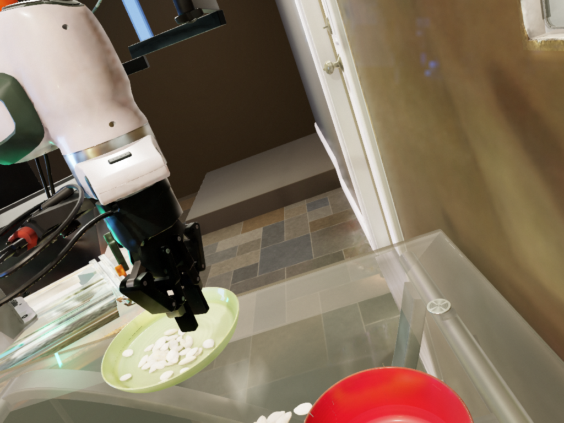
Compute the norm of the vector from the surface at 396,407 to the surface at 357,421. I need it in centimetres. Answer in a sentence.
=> The real-world distance between the surface at 396,407 and the surface at 357,421 is approximately 3.4 cm.
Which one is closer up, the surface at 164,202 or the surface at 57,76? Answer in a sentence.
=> Of the surface at 164,202 and the surface at 57,76, nearest the camera position is the surface at 57,76.
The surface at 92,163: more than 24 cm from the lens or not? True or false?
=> true
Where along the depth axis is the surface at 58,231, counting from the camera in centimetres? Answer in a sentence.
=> The estimated depth of the surface at 58,231 from the camera is 34.7 cm.
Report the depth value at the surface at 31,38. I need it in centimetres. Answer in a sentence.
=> Measured from the camera, the surface at 31,38 is 36.6 cm away.
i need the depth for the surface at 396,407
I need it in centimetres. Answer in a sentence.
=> From the viewpoint of this photo, the surface at 396,407 is 35.4 cm away.
